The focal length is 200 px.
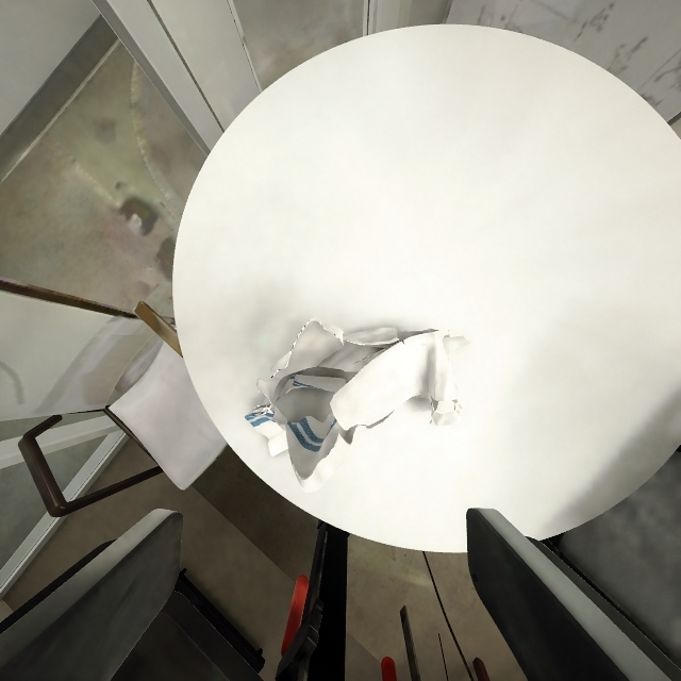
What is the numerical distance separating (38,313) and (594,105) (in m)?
1.105

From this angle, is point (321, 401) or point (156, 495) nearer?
point (321, 401)

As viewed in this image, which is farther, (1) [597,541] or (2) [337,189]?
(1) [597,541]

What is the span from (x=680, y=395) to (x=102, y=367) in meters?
1.229

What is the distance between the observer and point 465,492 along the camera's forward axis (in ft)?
0.989

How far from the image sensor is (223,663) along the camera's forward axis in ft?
0.695

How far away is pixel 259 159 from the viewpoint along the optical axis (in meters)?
0.356

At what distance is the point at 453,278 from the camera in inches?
12.72

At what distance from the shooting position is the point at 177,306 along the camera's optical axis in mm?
347

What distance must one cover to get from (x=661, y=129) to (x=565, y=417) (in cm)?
49.4

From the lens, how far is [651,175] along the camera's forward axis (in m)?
0.316

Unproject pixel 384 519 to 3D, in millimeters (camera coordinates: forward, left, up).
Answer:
(306, -69, -278)

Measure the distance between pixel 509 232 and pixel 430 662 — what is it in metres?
1.760

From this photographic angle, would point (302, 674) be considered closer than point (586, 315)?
Yes

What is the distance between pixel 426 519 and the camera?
30.2 cm

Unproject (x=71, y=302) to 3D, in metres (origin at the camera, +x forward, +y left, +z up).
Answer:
(0.435, 0.593, 0.083)

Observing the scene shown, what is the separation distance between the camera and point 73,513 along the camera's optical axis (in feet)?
3.456
